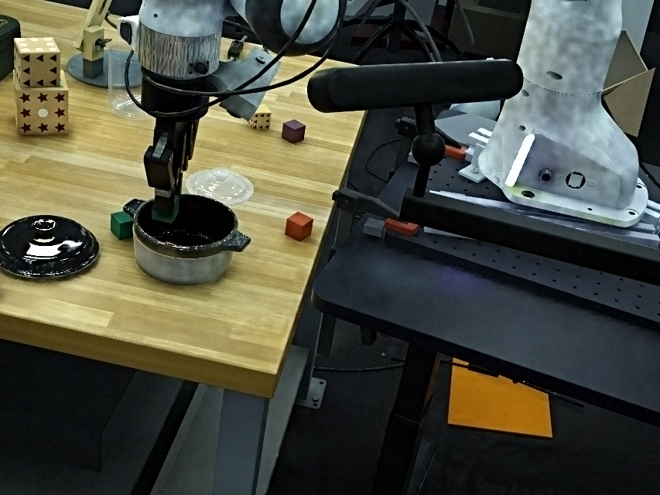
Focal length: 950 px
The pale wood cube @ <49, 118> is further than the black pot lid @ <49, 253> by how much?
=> 26.8 cm
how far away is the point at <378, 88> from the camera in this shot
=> 66.4 cm
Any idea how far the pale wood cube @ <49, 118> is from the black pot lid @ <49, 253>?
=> 33.8 cm
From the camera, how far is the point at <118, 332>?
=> 103.6 cm
